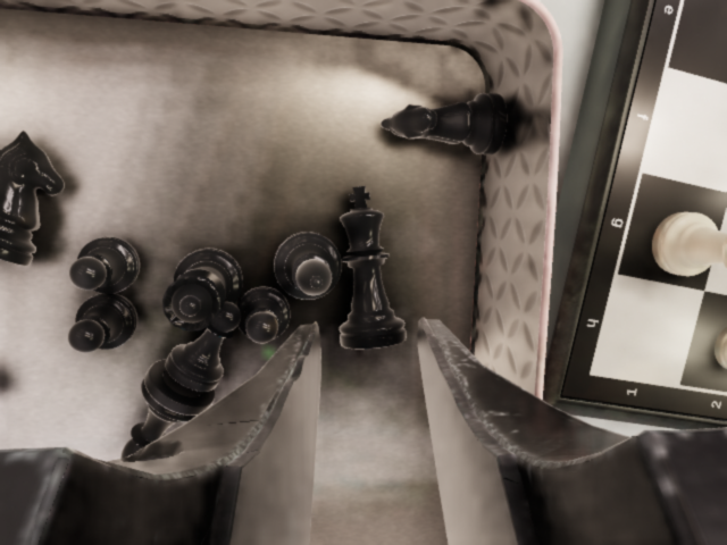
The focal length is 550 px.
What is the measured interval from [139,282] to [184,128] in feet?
0.150

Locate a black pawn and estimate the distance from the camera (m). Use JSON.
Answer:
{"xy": [274, 320], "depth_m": 0.145}

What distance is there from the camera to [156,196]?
6.20 inches

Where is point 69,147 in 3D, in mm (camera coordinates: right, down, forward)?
(-81, -35, 152)

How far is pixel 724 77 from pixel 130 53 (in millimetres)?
175

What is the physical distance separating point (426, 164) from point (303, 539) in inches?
4.27

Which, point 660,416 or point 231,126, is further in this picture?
point 660,416

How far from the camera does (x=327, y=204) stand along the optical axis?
166 mm

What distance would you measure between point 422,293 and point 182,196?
7.7 cm

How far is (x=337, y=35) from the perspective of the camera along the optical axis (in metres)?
0.159

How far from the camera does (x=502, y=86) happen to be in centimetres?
15.8

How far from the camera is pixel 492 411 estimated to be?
8.5 cm

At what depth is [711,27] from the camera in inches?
6.53

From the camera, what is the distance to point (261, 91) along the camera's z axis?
0.519 feet

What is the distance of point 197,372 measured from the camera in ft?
0.493

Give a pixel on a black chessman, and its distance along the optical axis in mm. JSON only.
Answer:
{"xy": [491, 112], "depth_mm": 152}

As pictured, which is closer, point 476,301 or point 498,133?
point 498,133

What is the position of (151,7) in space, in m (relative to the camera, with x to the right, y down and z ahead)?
(-0.055, -0.069, 0.144)

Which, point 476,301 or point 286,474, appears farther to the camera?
point 476,301
